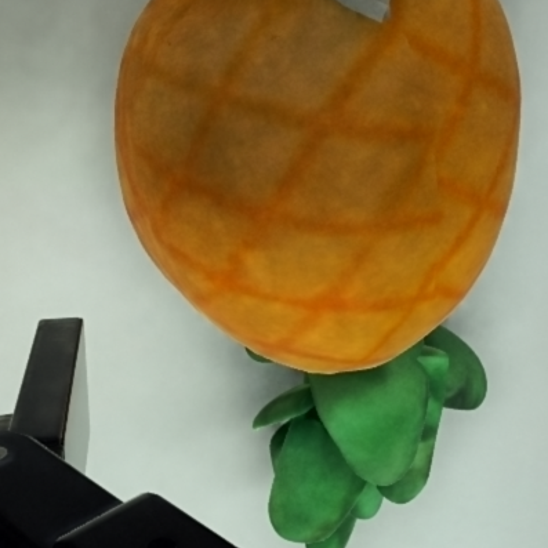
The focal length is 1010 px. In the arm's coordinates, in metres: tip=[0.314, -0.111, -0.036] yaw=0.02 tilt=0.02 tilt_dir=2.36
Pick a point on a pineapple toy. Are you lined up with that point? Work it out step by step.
Pineapple toy: at (301, 50)
Going straight down, the gripper lands at: (319, 281)
Gap right in the picture ≈ -0.003 m
Gap up in the picture ≈ 0.045 m
Picture right, in the arm's axes = (cos(yaw), sin(yaw)) = (cos(0.02), sin(0.02)) = (1.000, 0.020)
Picture up, in the arm's axes = (-sin(yaw), cos(yaw)) = (-0.020, 1.000)
Move = gap right · picture right + gap up · picture up = -0.003 · (1.000, 0.020) + 0.045 · (-0.020, 1.000) = (-0.004, 0.045) m
Goal = tip + move = (0.314, -0.111) + (-0.004, 0.045) = (0.310, -0.066) m
Length of the move = √((-0.004)² + 0.045²) = 0.045 m
Lined up (within 0.02 m)? 0.045 ≥ 0.02, so no
